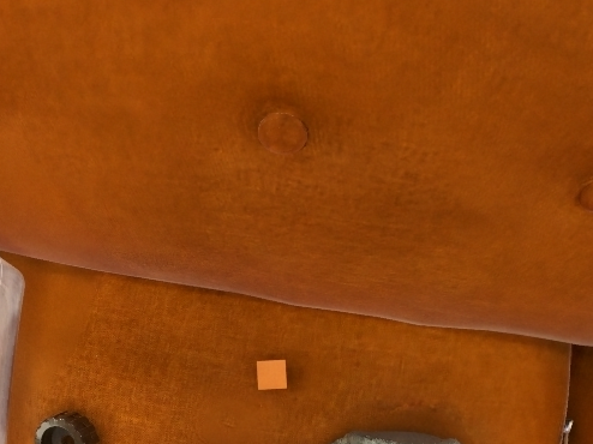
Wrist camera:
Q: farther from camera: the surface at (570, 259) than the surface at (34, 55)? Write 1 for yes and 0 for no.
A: 1
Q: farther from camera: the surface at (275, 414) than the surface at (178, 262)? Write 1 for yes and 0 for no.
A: 1
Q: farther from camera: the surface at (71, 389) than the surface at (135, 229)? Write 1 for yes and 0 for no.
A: 1
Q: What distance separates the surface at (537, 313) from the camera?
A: It's about 28 cm away.
